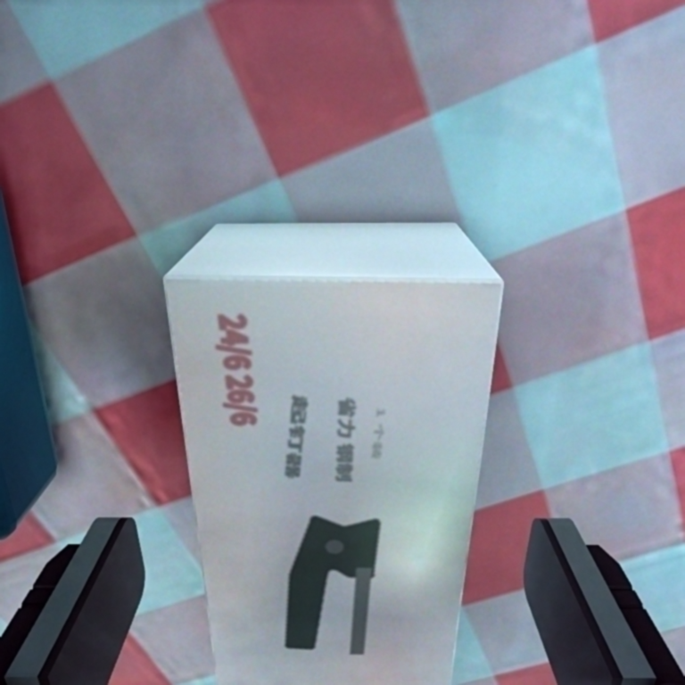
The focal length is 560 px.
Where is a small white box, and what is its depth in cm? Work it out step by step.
Location: (351, 524)
Edges: (186, 453), (482, 453)
Span in pixels = 482 − 186 = 296 px
Real span ≈ 6.2 cm
Depth = focal length × real span / span in pixels = 560 × 6.2 / 296 = 11.7 cm
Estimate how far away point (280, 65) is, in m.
0.130
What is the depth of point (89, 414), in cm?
16.9
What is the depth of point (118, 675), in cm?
21.9
